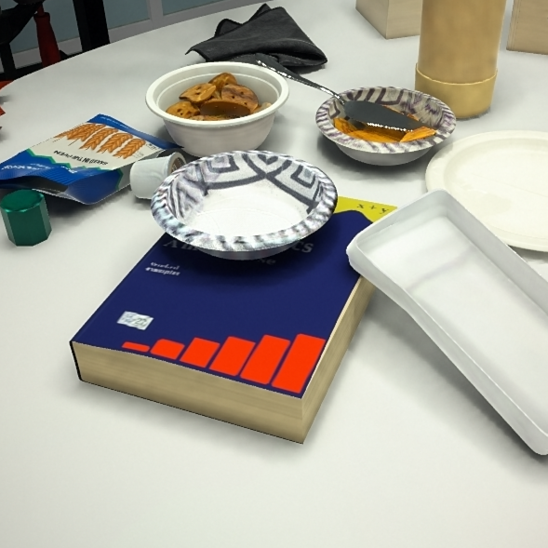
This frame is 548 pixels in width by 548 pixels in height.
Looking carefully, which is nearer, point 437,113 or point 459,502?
point 459,502

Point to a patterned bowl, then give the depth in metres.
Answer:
(258,206), 0.685 metres

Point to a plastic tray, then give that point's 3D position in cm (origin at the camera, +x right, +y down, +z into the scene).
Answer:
(447, 299), at (13.5, 1.9, 60.0)

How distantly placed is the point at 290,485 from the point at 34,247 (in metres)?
0.36

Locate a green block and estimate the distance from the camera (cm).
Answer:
(28, 205), 71.4 cm

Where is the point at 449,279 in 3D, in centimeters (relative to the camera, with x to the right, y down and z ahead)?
(13.9, 0.4, 61.4)

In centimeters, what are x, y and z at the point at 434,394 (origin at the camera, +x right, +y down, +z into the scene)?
(11.8, 8.8, 57.0)

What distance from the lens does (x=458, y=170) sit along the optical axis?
80.8 cm

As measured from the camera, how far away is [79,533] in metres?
0.49

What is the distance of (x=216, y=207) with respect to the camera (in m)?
0.69

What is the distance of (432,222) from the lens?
0.66 metres

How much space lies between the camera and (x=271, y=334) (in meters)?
0.56

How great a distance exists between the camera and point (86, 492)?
512 mm

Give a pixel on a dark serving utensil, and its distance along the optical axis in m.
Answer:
(365, 112), 0.859 m

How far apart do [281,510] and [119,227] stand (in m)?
0.36

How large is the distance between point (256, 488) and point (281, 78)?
1.650 feet

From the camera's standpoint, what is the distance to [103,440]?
0.55m

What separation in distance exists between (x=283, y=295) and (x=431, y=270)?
0.12 meters

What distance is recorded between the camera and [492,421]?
1.796 feet

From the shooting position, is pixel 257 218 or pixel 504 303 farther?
pixel 257 218
